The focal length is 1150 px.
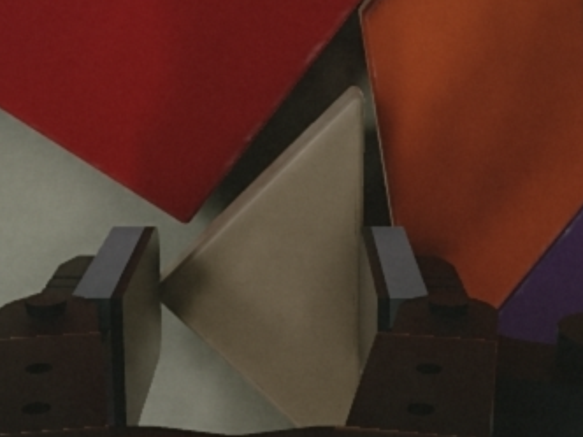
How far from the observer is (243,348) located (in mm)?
184

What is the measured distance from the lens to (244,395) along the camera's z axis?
208 mm

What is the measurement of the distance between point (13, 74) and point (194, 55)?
29mm

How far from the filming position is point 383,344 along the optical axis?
115 millimetres

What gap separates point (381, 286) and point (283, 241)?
0.105 feet

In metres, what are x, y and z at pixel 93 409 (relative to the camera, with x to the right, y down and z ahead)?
(-0.017, 0.017, 0.100)

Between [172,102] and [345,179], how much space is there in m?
0.03

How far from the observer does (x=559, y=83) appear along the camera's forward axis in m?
0.18

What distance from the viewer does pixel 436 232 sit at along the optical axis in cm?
19.0

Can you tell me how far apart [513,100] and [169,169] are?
57 mm

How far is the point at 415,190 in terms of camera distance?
188 millimetres

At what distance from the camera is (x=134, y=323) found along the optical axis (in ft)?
0.51

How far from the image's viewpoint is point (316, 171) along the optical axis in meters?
0.18

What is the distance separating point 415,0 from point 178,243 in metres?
0.06

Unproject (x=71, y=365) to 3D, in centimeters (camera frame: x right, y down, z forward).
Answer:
(-2.1, 1.4, 11.0)

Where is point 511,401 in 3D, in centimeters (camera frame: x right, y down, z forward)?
(2.5, 2.1, 13.3)

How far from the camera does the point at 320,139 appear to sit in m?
0.17
